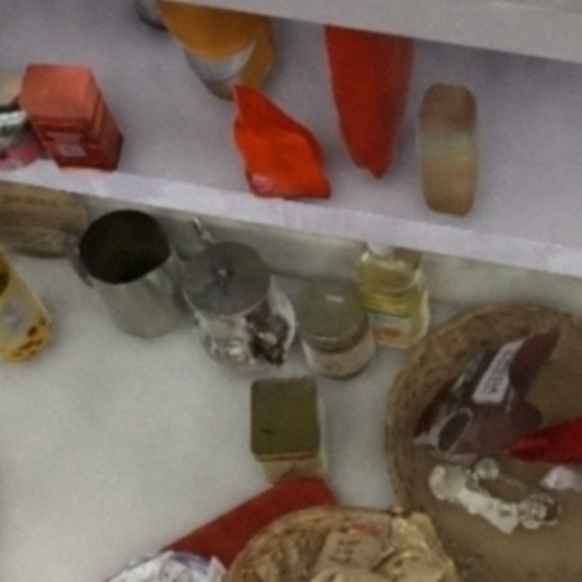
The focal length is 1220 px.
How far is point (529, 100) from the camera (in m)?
0.91
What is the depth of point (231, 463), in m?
1.32
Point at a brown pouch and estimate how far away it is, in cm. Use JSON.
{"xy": [498, 406], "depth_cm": 120.8}
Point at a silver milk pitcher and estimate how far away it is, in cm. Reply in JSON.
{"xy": [144, 262], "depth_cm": 141.4}
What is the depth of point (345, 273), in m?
1.37
